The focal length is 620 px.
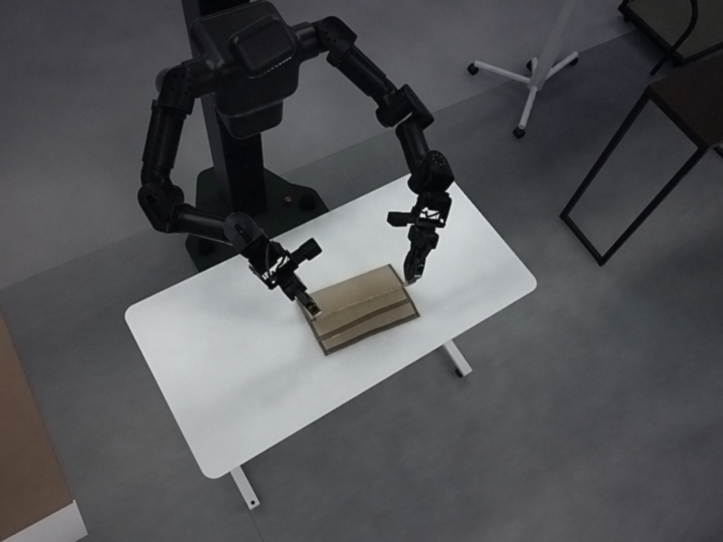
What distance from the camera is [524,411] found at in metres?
2.67

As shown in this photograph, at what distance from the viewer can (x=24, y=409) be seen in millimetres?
2468

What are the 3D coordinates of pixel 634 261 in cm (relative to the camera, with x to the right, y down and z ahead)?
(135.8, -4.7, 310.0)

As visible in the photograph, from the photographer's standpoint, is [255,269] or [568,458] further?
[568,458]

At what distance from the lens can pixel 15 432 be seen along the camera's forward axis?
2.42 m

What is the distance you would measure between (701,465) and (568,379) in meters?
0.64

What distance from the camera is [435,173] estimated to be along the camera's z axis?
5.637 ft

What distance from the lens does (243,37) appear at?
1.53 metres

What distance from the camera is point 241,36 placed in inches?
60.20

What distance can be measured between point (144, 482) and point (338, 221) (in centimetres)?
126.5

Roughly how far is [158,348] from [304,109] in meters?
1.90

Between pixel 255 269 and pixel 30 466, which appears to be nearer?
pixel 255 269

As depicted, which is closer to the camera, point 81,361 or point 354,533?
point 354,533

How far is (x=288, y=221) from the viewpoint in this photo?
2635 millimetres

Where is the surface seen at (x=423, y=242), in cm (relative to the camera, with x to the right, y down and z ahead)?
(17.5, -8.1, 176.7)

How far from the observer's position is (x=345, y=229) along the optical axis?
2097mm

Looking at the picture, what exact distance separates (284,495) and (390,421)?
51.6 cm

